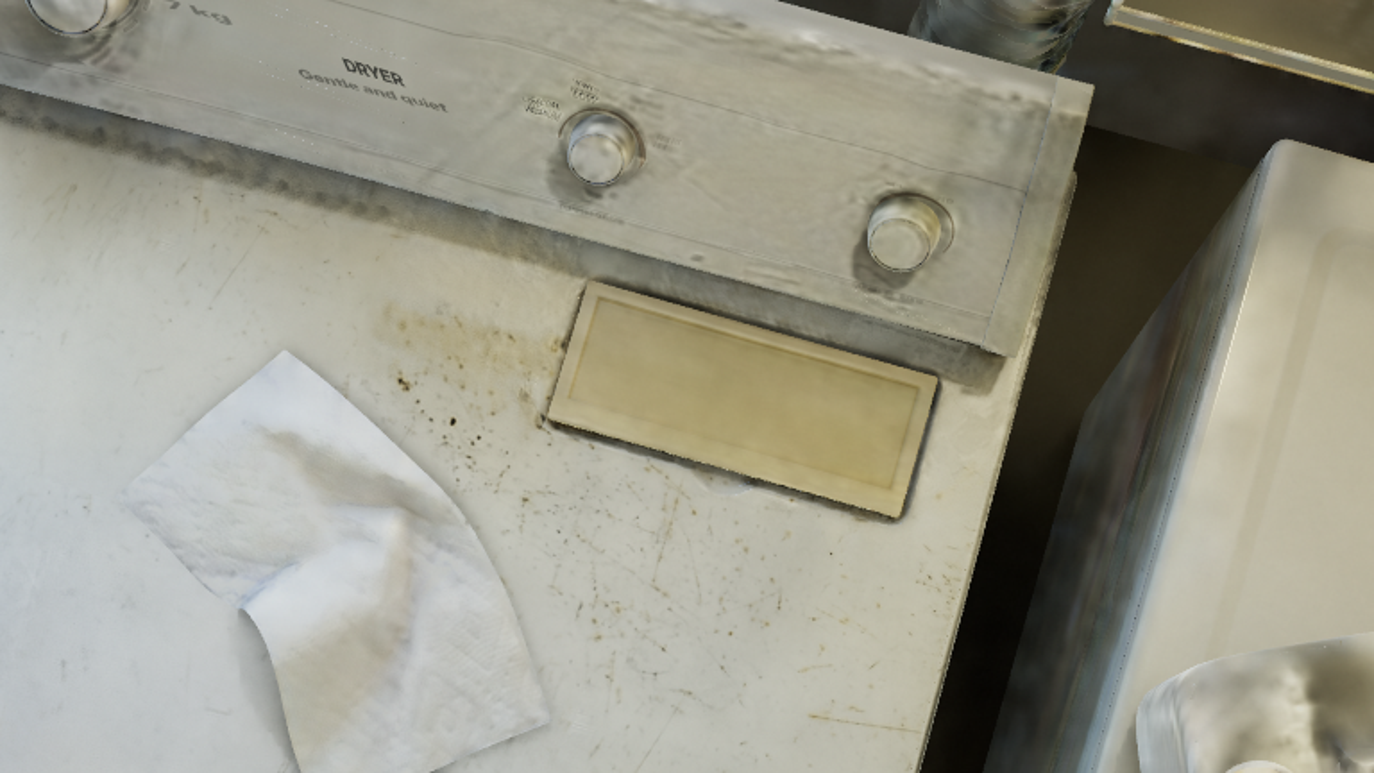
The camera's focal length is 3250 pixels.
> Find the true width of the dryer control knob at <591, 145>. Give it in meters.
0.04 m
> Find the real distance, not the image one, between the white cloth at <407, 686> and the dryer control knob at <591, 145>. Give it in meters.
0.34 m
